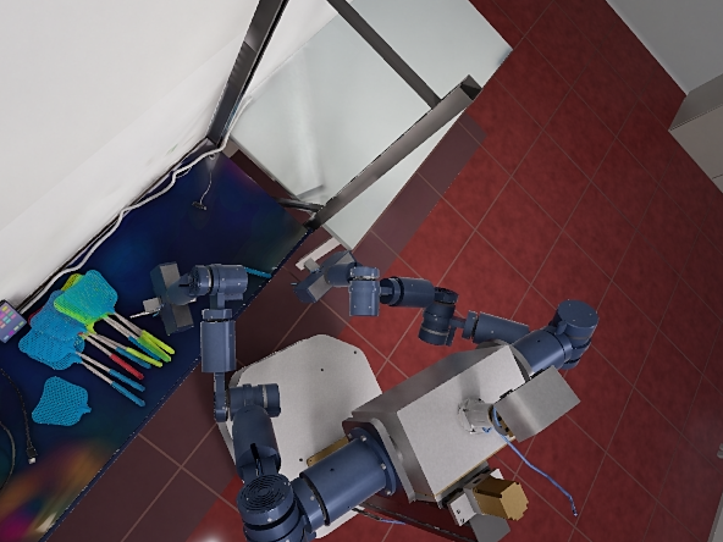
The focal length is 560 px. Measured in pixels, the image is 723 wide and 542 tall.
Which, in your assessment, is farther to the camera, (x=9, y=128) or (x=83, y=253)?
(x=83, y=253)

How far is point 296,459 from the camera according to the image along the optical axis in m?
1.801

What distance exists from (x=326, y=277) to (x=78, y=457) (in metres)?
0.715

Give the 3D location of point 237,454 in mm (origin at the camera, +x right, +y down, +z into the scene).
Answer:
(-227, 336, 1014)

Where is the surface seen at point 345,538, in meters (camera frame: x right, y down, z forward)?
(-0.066, 1.071, 2.216)

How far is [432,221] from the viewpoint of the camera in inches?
107.90

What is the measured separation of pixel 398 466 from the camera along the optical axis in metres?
0.988

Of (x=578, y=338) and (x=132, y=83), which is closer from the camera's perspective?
(x=132, y=83)

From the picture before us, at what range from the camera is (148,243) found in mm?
1468

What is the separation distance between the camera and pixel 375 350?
8.054 ft

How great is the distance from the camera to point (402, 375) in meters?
2.484

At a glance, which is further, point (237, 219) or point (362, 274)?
point (237, 219)

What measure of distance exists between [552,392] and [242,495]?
1.764ft

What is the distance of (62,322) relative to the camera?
1322mm

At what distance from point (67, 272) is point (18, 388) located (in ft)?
0.952

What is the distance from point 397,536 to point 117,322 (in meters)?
1.549

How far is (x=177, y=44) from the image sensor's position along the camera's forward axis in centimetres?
91.4
